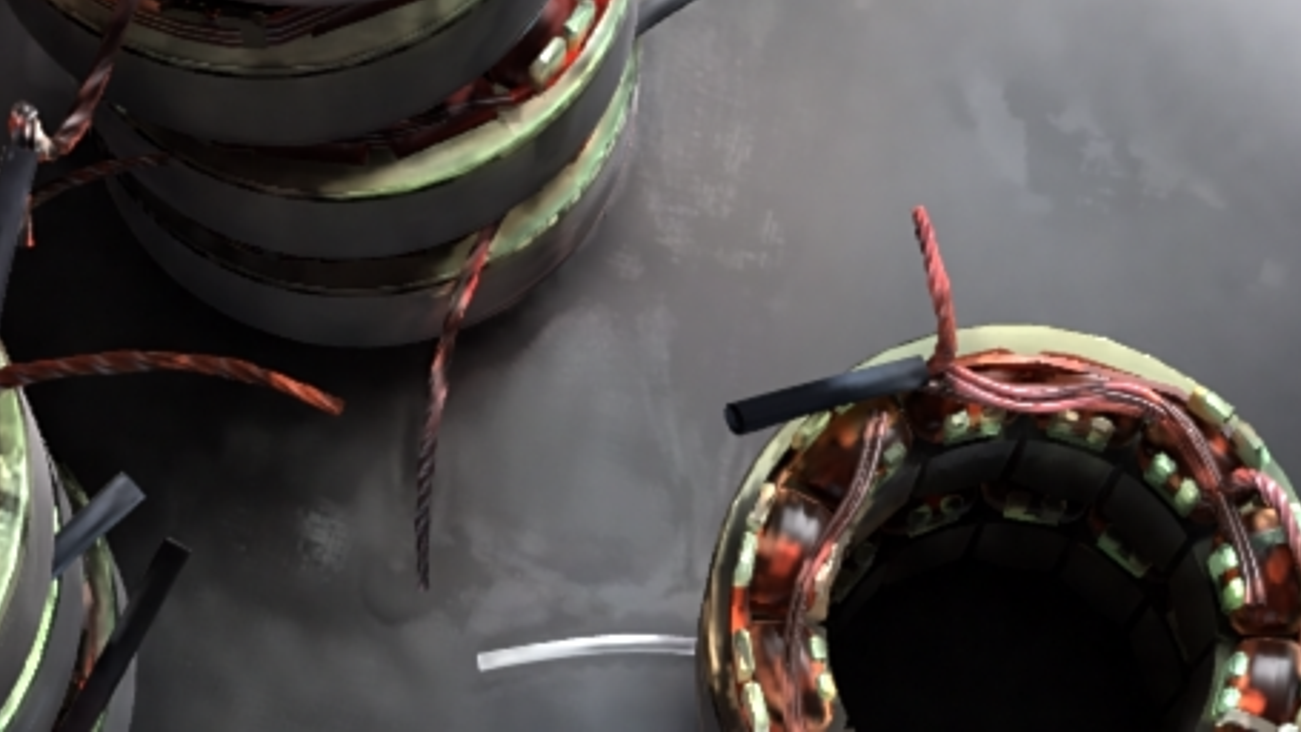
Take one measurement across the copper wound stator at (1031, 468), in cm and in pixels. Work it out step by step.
Actual size ~ 10.2 cm
Edges: (749, 468), (1280, 468)
Apparent size = 1280 - 749 = 531 px
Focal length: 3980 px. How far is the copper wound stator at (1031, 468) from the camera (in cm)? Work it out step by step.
Distance = focal length * actual size / apparent size = 3980 * 10.2 / 531 = 76.5 cm
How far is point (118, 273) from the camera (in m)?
0.87
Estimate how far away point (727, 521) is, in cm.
75.4
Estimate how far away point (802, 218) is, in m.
0.89
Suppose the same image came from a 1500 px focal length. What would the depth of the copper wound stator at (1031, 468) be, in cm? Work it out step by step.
Distance = focal length * actual size / apparent size = 1500 * 10.2 / 531 = 28.8 cm
